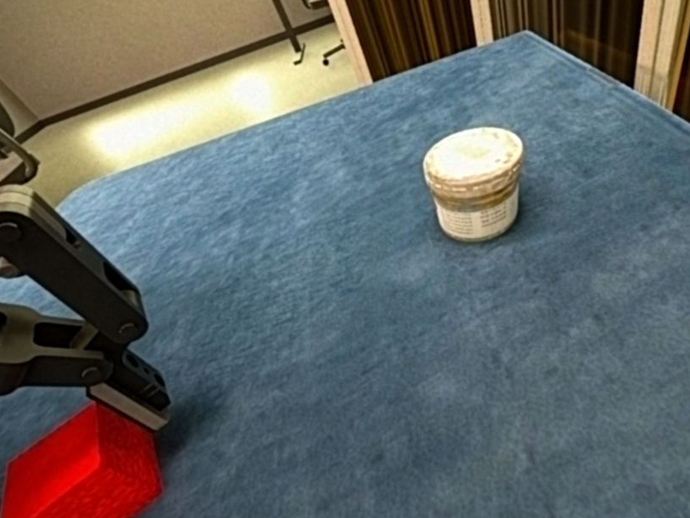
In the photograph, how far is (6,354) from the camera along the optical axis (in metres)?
0.140

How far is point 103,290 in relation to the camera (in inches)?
5.69

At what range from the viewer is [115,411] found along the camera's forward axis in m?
0.169

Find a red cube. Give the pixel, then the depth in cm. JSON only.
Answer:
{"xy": [87, 464], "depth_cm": 16.7}

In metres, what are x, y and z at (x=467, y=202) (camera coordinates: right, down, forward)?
(0.068, -0.032, 0.189)

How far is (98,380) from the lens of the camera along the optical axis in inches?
6.26

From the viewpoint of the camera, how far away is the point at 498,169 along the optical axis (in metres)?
0.175

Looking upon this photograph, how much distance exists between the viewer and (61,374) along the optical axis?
0.152m

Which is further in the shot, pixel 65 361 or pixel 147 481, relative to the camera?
pixel 147 481

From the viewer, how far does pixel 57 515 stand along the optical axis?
0.545ft

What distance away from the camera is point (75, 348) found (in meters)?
0.161

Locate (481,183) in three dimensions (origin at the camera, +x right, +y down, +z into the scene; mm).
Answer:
(71, -40, 177)

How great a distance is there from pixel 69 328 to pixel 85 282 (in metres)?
0.036

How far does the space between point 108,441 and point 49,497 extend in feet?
0.071

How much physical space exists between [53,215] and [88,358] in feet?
0.164

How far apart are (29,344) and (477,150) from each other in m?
0.200

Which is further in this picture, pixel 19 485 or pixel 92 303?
pixel 19 485
